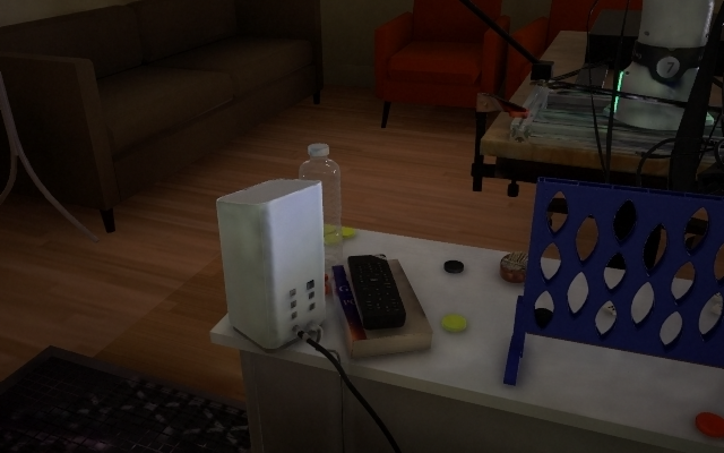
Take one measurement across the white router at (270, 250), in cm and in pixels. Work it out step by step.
Actual size ≈ 22.0 cm
Opposite edges: (268, 181), (275, 353)
Apparent size = sqrt((275 - 268)^2 + (353 - 181)^2) = 172 px
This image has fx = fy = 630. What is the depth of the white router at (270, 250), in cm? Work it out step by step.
Depth = focal length * actual size / apparent size = 630 * 22.0 / 172 = 80.6 cm
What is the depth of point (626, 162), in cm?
114.7
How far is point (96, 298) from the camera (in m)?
2.065
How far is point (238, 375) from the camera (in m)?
1.716
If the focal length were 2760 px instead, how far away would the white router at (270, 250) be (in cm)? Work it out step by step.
Depth = focal length * actual size / apparent size = 2760 * 22.0 / 172 = 353.0 cm
